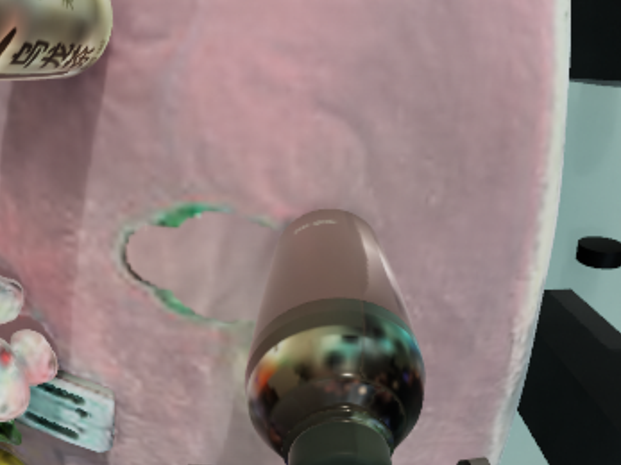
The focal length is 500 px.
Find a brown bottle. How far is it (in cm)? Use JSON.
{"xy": [339, 335], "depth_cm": 14.3}
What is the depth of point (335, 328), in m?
0.146
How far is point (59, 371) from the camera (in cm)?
31.1
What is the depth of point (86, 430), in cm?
30.9
